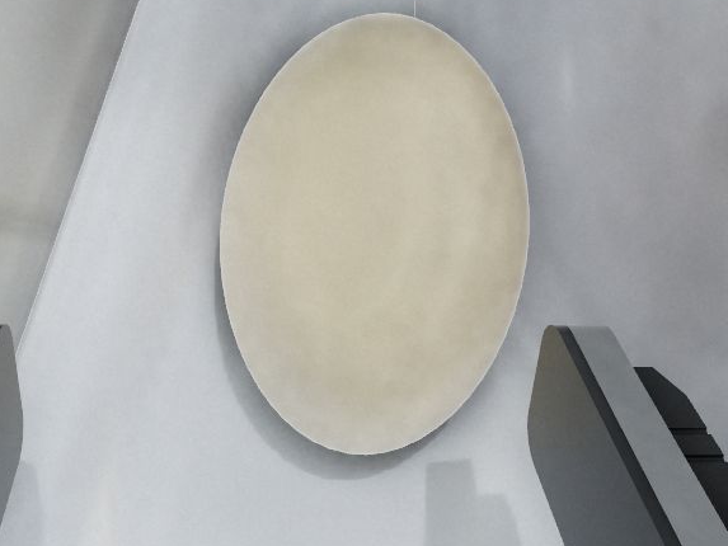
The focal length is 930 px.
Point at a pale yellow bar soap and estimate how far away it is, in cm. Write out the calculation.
Position in the image: (367, 208)
Edges: (374, 13), (374, 452)
Size in the image = 452 − 13 = 439 px
Real size ≈ 7.7 cm
Distance = focal length × real size ÷ size in the image = 930 × 7.7 ÷ 439 = 16.3 cm
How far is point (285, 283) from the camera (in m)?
0.16
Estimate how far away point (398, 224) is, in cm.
15.5
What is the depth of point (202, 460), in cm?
18.3
